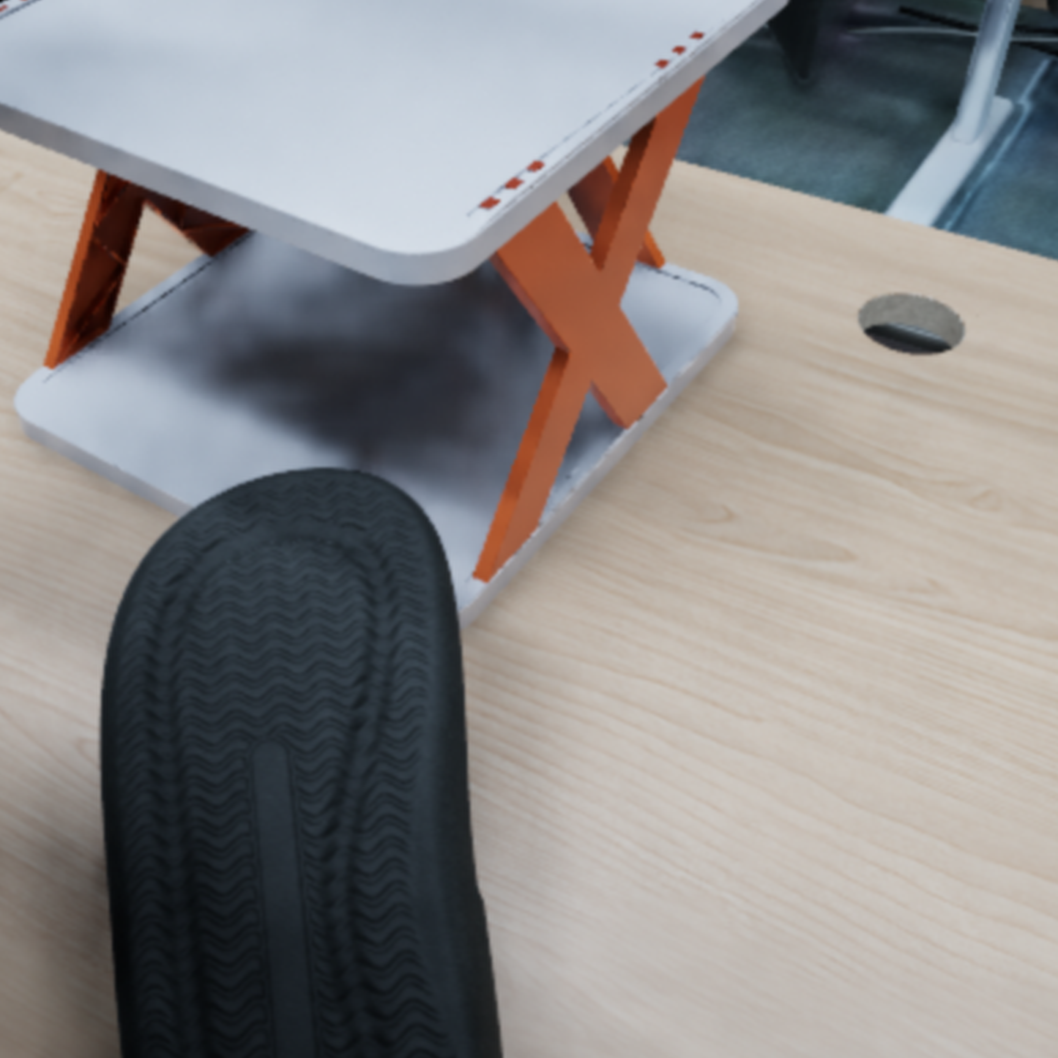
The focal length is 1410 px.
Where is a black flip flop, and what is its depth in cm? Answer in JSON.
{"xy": [334, 930], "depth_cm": 39.3}
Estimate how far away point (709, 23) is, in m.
0.514
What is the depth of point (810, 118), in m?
2.006
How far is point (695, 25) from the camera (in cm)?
51.7
